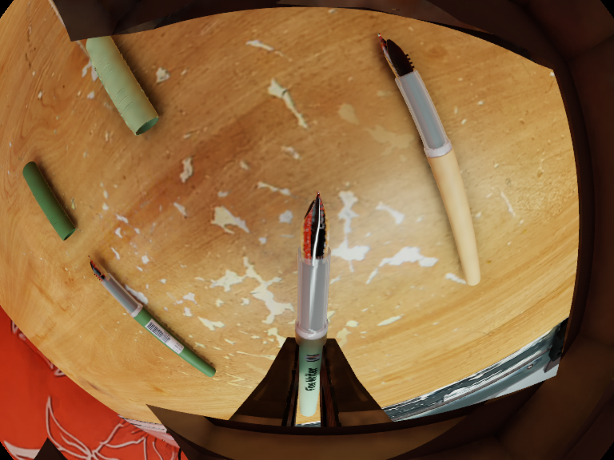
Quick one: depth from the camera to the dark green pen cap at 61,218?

~107 mm

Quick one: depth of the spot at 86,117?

~89 mm

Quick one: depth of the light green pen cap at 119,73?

~71 mm

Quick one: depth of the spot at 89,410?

~324 mm

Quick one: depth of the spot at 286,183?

~105 mm

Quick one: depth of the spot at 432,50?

~75 mm

